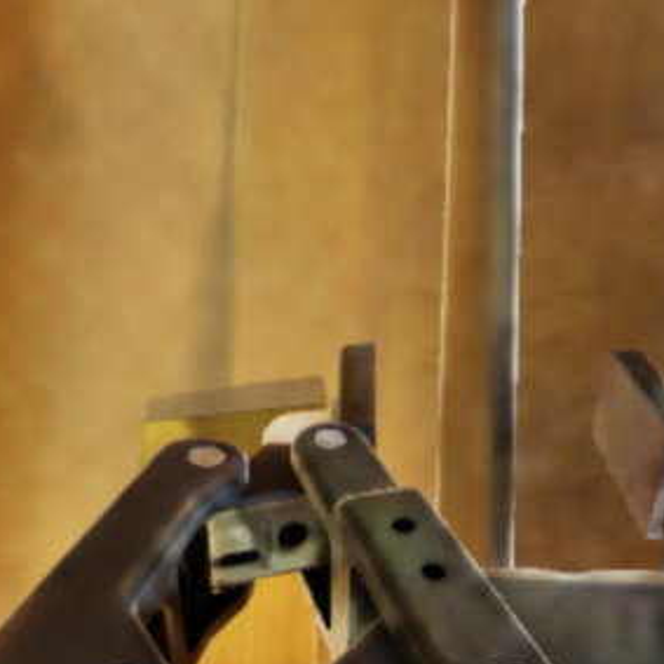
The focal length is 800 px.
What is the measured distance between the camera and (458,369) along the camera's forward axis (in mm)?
160

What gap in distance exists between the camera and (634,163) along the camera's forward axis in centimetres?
44.0

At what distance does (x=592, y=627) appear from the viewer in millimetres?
88

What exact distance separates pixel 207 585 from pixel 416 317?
0.402 metres

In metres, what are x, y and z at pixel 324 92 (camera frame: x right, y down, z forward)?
(-0.005, -0.174, 0.617)

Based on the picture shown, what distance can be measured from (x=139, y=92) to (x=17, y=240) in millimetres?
234

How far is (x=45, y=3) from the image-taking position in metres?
0.966

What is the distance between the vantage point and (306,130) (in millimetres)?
622

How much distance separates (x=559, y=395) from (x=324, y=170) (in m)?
0.258

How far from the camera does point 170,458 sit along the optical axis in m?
0.117

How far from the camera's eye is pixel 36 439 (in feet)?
2.606

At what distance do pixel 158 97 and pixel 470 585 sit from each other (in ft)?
2.444

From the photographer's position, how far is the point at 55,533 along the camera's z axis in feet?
2.424

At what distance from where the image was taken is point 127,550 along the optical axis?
0.097 metres

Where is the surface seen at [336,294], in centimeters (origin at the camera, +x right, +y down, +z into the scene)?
(0.3, -2.4, 56.4)

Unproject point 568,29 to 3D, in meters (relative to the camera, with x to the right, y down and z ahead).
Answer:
(0.138, -0.173, 0.487)
